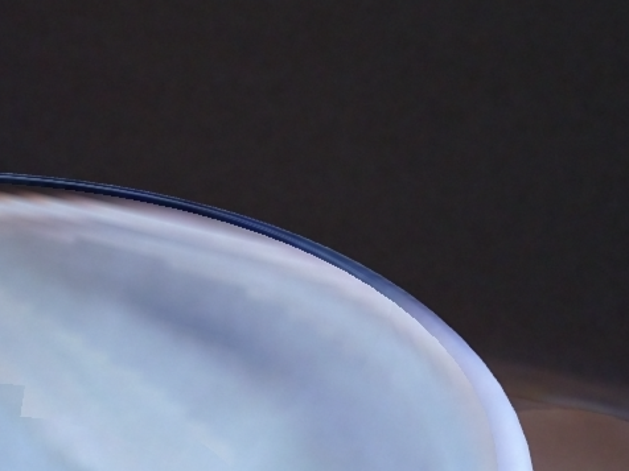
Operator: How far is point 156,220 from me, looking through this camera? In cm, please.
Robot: roughly 13.7 centimetres
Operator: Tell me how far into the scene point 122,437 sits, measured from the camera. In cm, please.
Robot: roughly 12.7 centimetres
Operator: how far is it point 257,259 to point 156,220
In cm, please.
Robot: roughly 1.9 centimetres
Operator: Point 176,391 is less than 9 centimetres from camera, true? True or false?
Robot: false
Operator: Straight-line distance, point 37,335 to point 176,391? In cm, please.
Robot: roughly 2.6 centimetres
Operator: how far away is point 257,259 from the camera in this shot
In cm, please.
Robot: roughly 13.1 centimetres
